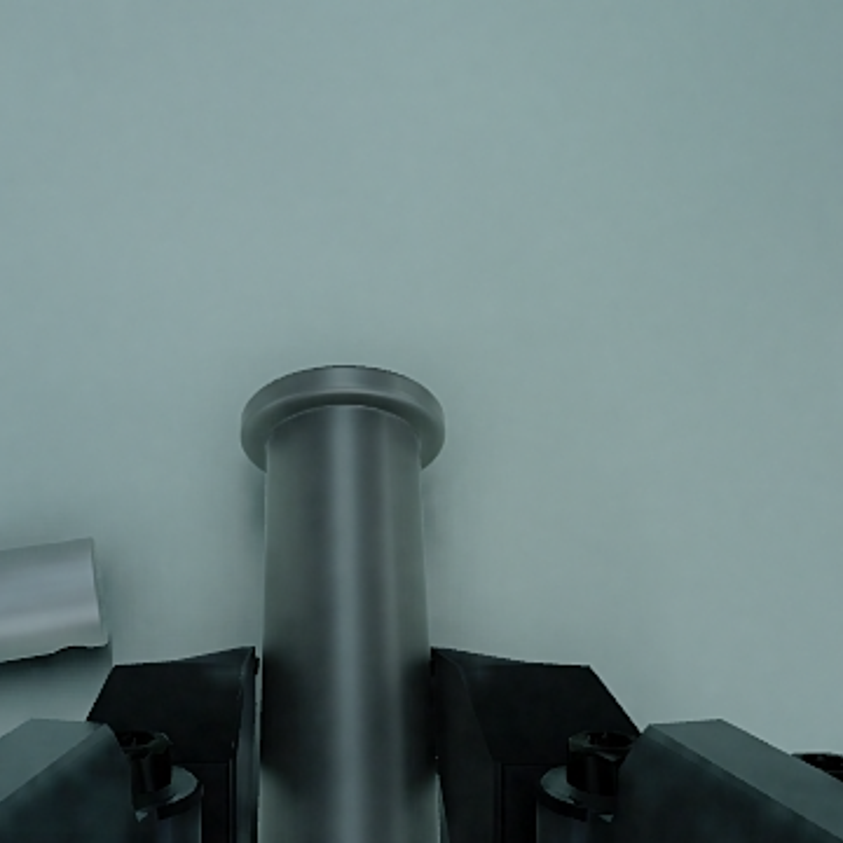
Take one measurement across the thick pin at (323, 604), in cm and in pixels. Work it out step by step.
Real size ≈ 1.9 cm
Opposite edges: (262, 604), (427, 604)
Apparent size = 427 − 262 = 165 px
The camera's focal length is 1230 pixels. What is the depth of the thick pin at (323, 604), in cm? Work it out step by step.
Depth = focal length × real size / apparent size = 1230 × 1.9 / 165 = 14.2 cm
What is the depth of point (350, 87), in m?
0.217
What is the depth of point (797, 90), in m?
0.217
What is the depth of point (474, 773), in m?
0.100
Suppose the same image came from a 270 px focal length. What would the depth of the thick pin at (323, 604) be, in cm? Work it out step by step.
Depth = focal length × real size / apparent size = 270 × 1.9 / 165 = 3.1 cm
